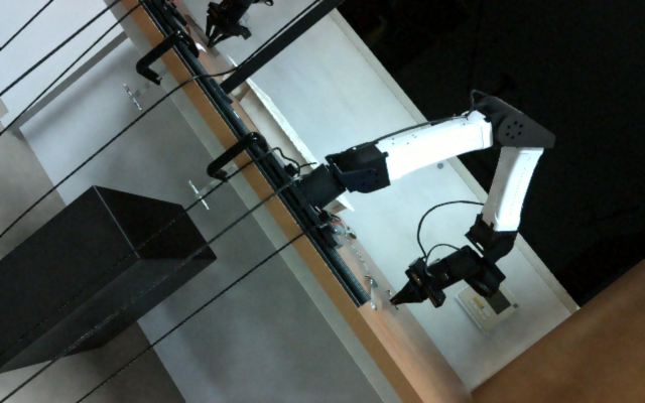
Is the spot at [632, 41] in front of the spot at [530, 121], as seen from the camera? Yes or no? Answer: no
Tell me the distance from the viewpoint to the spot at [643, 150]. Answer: Roughly 161 cm.
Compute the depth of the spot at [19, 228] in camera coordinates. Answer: 160 cm from the camera.
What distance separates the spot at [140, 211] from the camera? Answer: Its depth is about 127 cm.
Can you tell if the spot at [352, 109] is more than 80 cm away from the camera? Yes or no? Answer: yes
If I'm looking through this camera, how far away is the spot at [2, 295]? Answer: Close to 117 cm.
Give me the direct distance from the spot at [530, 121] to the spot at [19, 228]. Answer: Roughly 140 cm in a straight line.
